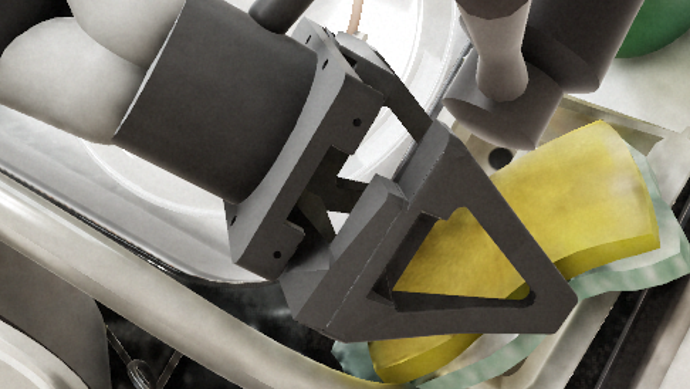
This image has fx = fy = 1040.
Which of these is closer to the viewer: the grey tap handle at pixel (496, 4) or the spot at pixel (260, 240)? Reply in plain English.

Out of the grey tap handle at pixel (496, 4) and the spot at pixel (260, 240), closest to the camera is the grey tap handle at pixel (496, 4).

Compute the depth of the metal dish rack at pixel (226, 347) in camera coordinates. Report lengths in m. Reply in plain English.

The distance from the camera to the metal dish rack at pixel (226, 347) comes out to 0.304 meters.

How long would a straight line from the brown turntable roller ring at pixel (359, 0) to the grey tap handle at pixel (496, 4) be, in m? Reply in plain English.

The real-world distance between the brown turntable roller ring at pixel (359, 0) and the grey tap handle at pixel (496, 4) is approximately 0.444 meters.

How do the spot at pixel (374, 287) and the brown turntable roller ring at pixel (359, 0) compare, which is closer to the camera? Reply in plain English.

Between the spot at pixel (374, 287) and the brown turntable roller ring at pixel (359, 0), the lens is nearest to the spot at pixel (374, 287).

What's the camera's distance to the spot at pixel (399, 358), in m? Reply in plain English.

Seen from the camera, the spot at pixel (399, 358) lies at a depth of 0.347 meters.

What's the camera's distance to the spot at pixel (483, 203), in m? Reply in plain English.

The z-distance from the camera to the spot at pixel (483, 203) is 0.292 meters.

